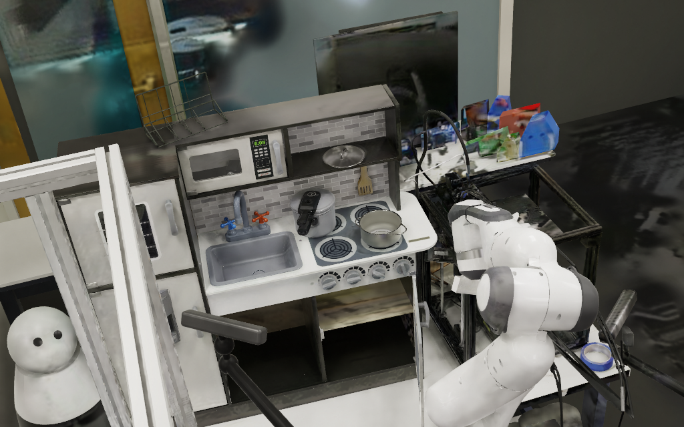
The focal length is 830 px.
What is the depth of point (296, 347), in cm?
264.1
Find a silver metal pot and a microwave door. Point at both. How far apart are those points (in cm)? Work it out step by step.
Silver metal pot: at (387, 228), depth ~ 237.6 cm
Microwave door: at (224, 169), depth ~ 220.8 cm
Offset across the image ~ 47.2 cm
Depth offset = 237.6 - 220.8 = 16.8 cm
Total distance = sqrt(offset across the image**2 + depth offset**2) = sqrt(47.2**2 + 16.8**2) = 50.1 cm
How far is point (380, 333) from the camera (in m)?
2.66
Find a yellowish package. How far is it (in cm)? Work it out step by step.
Position in the image: (509, 152)
Opposite edges: (507, 160), (509, 134)
Apparent span = sqrt((509 - 507)**2 + (160 - 134)**2) = 26 px
True span ~ 8.6 cm
Depth = focal length * true span / apparent span = 830 * 8.6 / 26 = 274.5 cm
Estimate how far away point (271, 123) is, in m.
2.18
